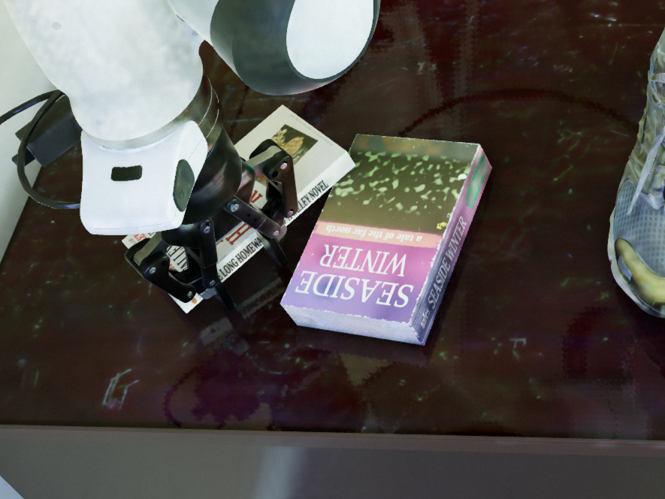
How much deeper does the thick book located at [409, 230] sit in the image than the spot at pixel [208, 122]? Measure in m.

0.131 m, approximately.

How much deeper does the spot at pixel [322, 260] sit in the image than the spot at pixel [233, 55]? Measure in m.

0.242 m, approximately.

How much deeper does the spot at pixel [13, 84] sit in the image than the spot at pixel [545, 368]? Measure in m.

0.318 m, approximately.

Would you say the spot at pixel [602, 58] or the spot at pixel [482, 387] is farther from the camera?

the spot at pixel [602, 58]

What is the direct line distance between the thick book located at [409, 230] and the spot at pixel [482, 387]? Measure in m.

Best guess: 0.138 m.

